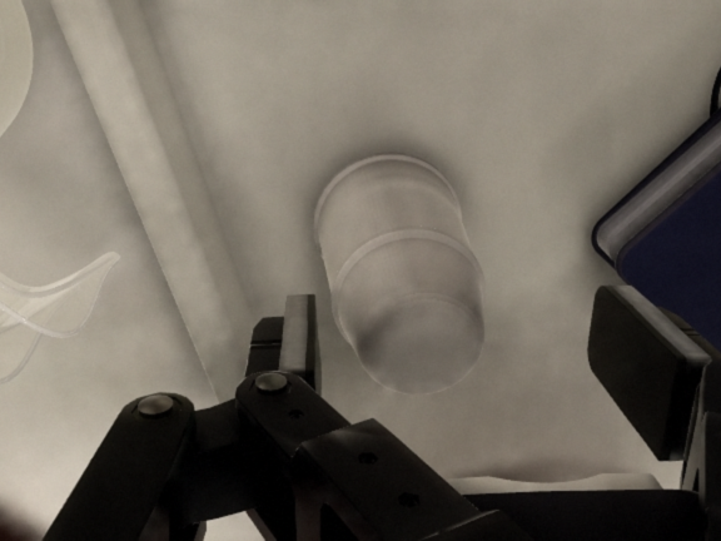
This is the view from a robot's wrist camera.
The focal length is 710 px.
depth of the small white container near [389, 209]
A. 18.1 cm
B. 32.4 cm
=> A
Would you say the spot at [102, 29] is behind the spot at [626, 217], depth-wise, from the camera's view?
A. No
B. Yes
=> A
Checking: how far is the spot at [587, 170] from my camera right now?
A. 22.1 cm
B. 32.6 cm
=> A
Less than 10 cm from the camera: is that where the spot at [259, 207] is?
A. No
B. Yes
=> A
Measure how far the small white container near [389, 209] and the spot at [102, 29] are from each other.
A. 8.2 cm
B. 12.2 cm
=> A
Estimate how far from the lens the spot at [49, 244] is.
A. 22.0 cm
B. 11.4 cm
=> A
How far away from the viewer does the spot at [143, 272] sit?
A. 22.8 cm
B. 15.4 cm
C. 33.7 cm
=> A
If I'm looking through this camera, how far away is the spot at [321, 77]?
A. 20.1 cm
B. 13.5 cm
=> A
